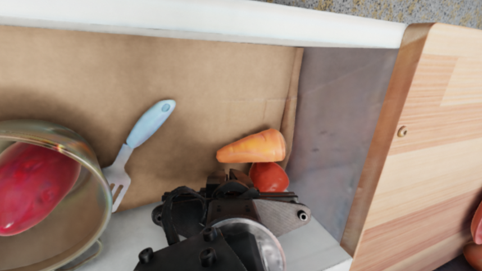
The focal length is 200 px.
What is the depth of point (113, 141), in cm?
14.6
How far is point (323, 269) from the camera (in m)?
0.139
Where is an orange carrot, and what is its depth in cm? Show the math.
Location: (254, 145)
Endpoints: (224, 146), (286, 144)
Span in pixels = √((286 - 224)² + (146 - 144)²) = 62 px
Real span ≈ 5.6 cm
Distance = focal length · real span / span in pixels = 200 · 5.6 / 62 = 18.1 cm
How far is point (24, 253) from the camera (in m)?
0.121
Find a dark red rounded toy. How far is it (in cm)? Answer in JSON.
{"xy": [35, 189], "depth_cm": 10.1}
